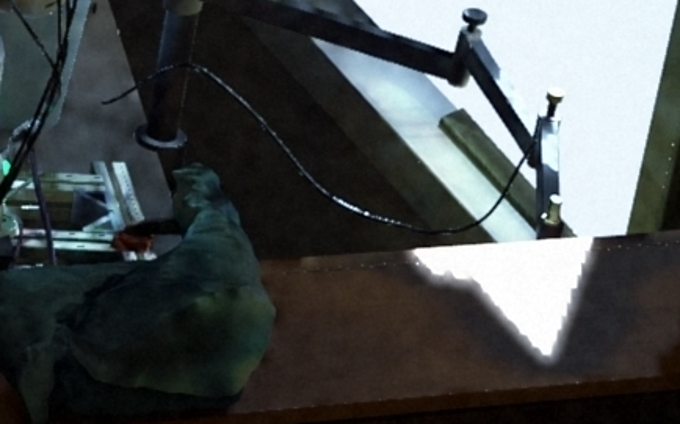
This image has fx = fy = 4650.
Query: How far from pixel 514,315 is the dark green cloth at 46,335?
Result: Approximately 0.46 m.
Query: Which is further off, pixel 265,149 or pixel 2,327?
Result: The more distant is pixel 265,149.
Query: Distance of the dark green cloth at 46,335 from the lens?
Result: The camera is 3.76 m from the dark green cloth at 46,335.
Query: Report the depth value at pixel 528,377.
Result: About 3.91 m.
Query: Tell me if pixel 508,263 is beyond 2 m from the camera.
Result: yes
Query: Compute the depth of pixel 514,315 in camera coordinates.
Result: About 4.01 m from the camera.
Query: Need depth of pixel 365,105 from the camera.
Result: The depth is 5.20 m.
